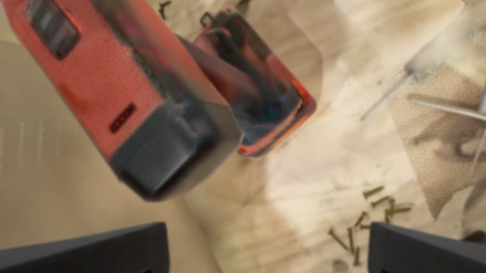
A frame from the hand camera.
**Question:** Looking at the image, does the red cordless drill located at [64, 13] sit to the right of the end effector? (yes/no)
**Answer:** No

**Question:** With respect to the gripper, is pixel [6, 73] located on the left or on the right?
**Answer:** Left

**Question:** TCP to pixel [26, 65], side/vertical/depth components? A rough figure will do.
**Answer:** Left 0.19 m, up 0.02 m, forward 0.23 m

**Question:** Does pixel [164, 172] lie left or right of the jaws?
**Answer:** Left

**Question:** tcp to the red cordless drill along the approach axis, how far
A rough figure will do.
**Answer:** 0.08 m

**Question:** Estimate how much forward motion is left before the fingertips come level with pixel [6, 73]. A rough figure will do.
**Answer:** 0.20 m

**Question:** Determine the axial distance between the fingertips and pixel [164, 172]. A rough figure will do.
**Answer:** 0.05 m

